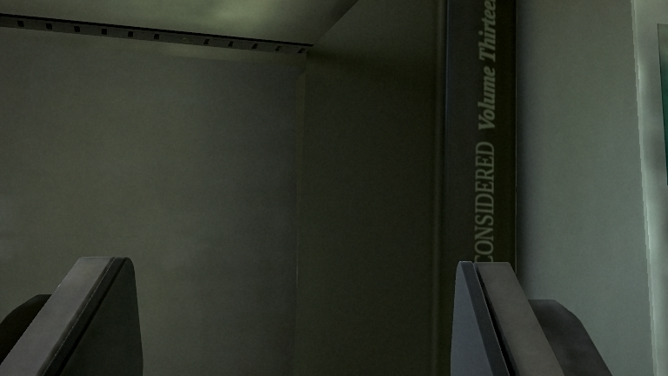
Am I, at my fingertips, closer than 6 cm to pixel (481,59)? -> no
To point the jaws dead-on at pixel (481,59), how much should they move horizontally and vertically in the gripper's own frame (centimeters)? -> right 4.8 / up 1.6
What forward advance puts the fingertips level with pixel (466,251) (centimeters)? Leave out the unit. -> 8.6
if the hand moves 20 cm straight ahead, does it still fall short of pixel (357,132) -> no
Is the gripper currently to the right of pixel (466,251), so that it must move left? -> no
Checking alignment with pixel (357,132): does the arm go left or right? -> right
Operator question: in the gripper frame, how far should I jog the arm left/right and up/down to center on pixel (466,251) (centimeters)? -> right 4.2 / down 3.3
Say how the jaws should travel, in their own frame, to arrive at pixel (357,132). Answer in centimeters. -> right 1.4 / down 2.4 / forward 16.9
